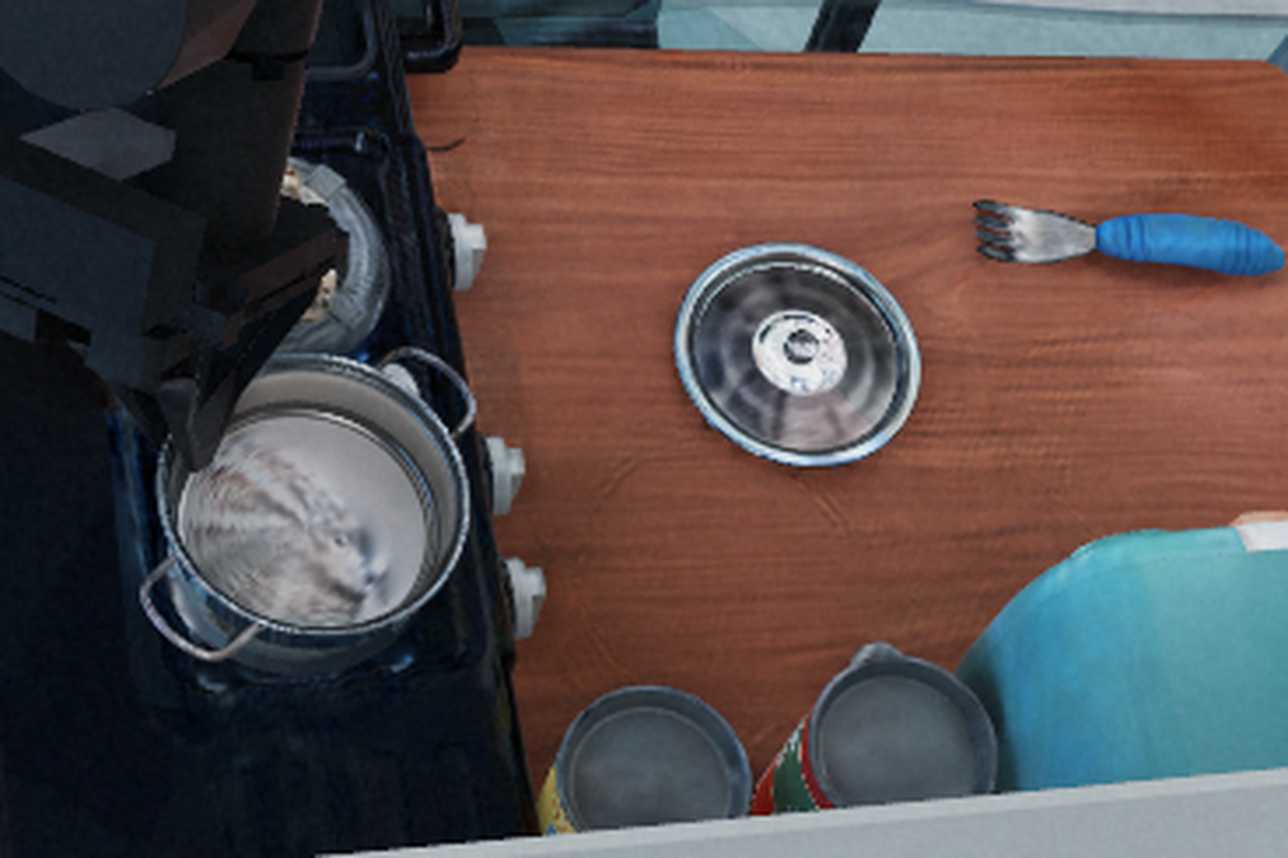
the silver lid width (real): 0.10 meters.
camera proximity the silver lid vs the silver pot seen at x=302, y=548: The silver pot.
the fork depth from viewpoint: 0.96 meters.
